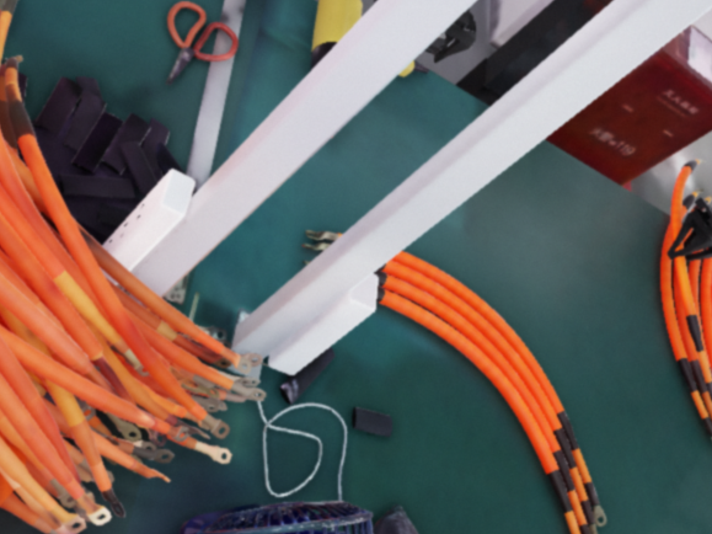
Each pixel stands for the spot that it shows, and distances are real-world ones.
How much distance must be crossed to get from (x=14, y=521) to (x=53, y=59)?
1.750 ft

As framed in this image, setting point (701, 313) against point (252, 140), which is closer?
point (252, 140)

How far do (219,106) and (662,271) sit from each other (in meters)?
0.854

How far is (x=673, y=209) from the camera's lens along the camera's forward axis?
1584mm

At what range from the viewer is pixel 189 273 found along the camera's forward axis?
1131mm

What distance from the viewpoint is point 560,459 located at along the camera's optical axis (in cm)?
131.2

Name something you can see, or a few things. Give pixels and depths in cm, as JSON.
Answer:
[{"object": "white beams", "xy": [628, 38], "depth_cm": 67.6}]

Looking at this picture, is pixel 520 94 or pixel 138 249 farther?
pixel 138 249

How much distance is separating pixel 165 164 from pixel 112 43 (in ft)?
0.585

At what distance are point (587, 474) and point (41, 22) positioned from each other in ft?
3.025

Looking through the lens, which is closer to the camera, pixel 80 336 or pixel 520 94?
pixel 520 94

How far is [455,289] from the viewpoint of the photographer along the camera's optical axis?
134.4cm

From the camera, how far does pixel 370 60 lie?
711mm

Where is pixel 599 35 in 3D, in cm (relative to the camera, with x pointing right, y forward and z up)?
(17.8, 68.5, 17.0)

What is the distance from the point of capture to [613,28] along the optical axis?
672 mm

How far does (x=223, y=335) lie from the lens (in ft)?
3.632

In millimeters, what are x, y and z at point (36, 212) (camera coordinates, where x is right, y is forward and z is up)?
(-284, 887, 49)

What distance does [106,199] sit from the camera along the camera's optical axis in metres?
1.093
